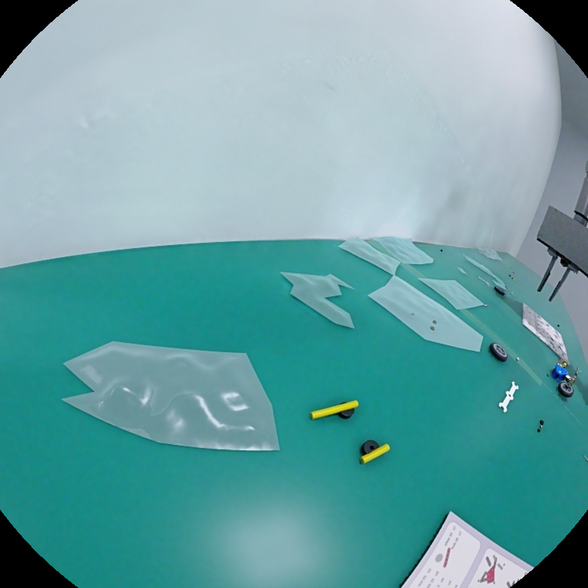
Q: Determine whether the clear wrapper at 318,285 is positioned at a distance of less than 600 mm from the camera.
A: yes
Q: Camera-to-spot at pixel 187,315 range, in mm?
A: 205
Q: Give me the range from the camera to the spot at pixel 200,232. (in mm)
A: 316
